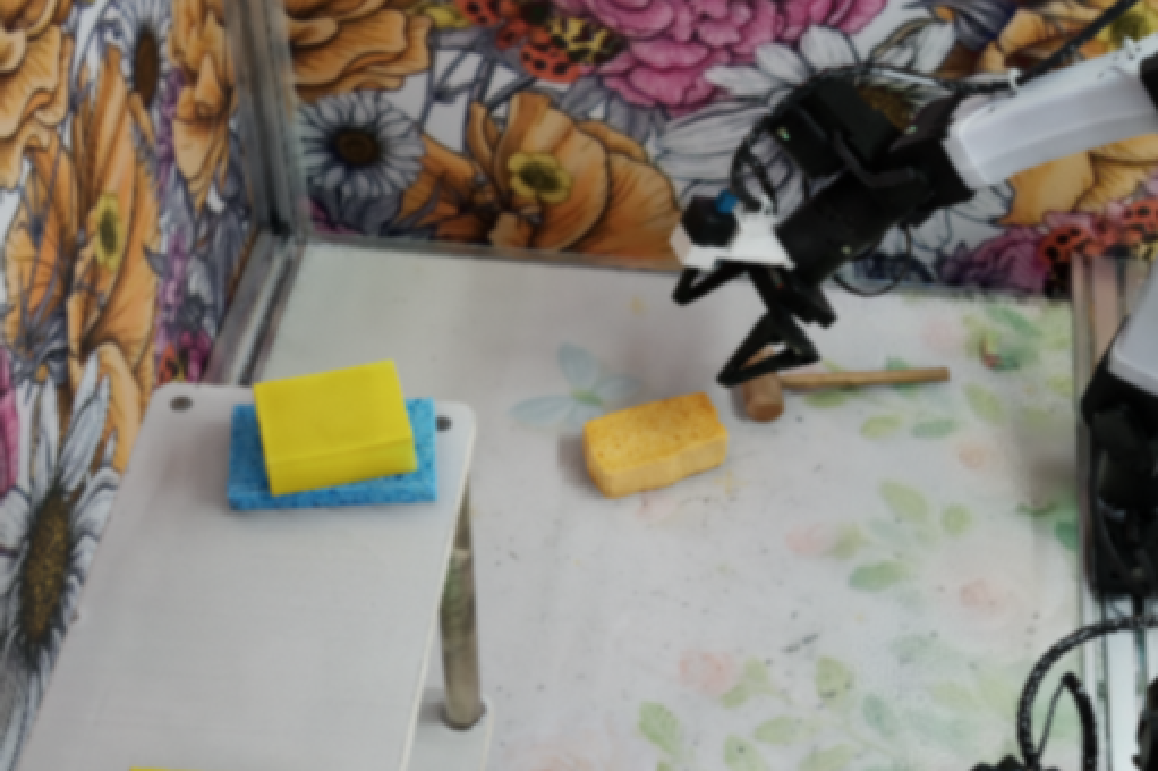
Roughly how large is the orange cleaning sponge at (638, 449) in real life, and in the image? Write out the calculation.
Real size ≈ 11.5 cm
Edges: (587, 464), (722, 425)
Apparent size = √((722 − 587)² + (464 − 425)²) = 141 px
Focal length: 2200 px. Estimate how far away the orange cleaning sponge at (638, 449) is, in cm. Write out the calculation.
Distance from the camera = focal length × real size / apparent size = 2200 × 11.5 / 141 = 179.4 cm
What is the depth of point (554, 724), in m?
1.62
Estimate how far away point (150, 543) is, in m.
1.26
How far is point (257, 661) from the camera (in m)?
1.21
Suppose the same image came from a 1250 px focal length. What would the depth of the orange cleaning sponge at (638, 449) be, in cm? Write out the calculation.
Distance from the camera = focal length × real size / apparent size = 1250 × 11.5 / 141 = 102.0 cm
